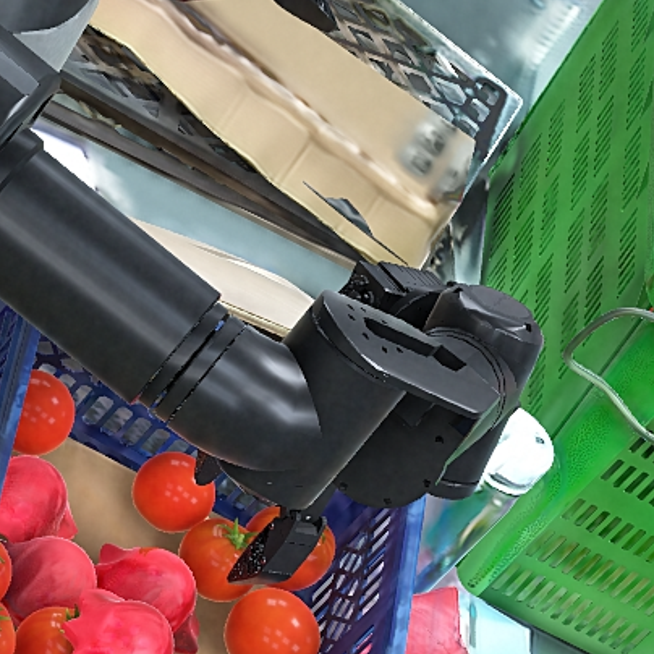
1. Please report the distance between the lens and the green crate at (575, 199). (Unit: meters)
3.22 m
2. I'd like the distance from the camera to the surface at (366, 287). (Unit: meters)
2.56 m
3. Tell me how far into the scene the surface at (290, 426) sits, measured from the camera. (Unit: meters)
2.23 m
4. Which is the closer of the two, the surface at (326, 361) or the surface at (625, 76)?
the surface at (326, 361)
5. Looking at this photo, what's the depth of the surface at (144, 360) (meters)?
2.21 m
